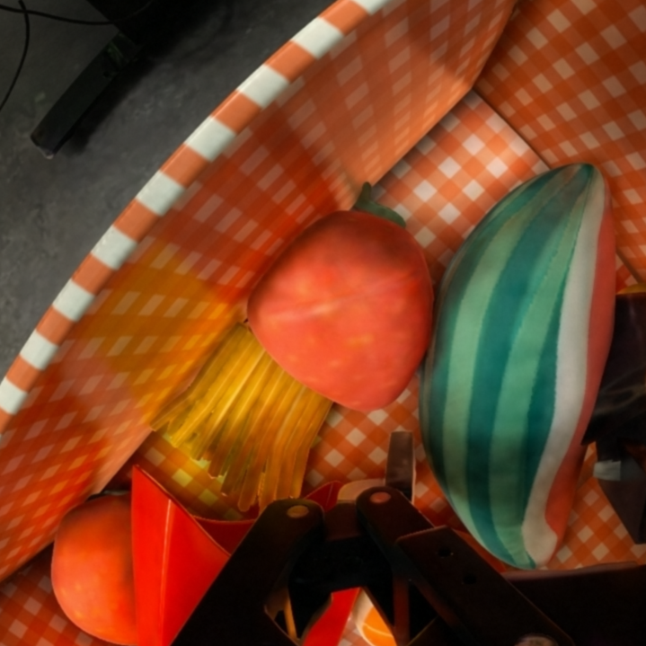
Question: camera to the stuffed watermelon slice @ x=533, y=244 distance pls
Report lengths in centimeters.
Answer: The stuffed watermelon slice @ x=533, y=244 sits about 11.9cm away.

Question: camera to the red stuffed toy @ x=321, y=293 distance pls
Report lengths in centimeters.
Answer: The red stuffed toy @ x=321, y=293 sits about 11.9cm away.

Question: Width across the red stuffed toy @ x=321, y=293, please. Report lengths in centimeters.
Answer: I'd put it at 4.5cm.

